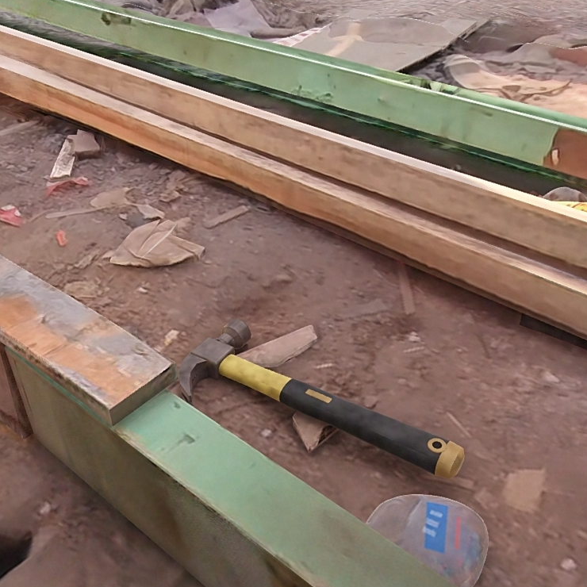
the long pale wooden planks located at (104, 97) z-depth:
37.3 in.
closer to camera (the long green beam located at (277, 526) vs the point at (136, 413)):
The long green beam located at (277, 526).
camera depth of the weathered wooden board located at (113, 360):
19.1 in.
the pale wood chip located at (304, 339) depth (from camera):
26.1 in.
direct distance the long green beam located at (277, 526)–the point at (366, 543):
2.1 in.
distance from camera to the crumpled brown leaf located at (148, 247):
29.6 in.
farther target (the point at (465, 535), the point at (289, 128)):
The point at (289, 128).
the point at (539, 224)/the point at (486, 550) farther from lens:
The point at (539, 224).
